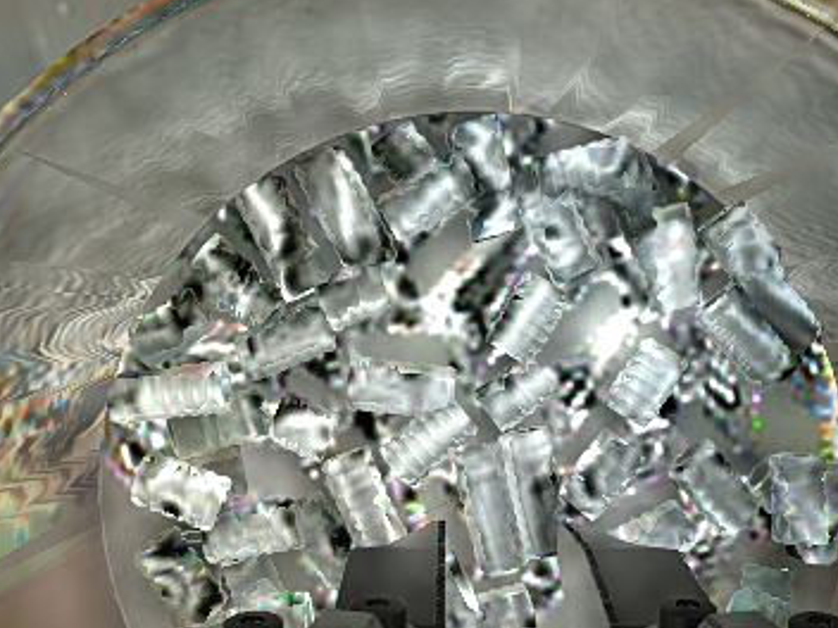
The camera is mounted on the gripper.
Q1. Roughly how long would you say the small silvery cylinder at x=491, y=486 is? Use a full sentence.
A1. Measured end to end, the small silvery cylinder at x=491, y=486 is approximately 0.9 inches.

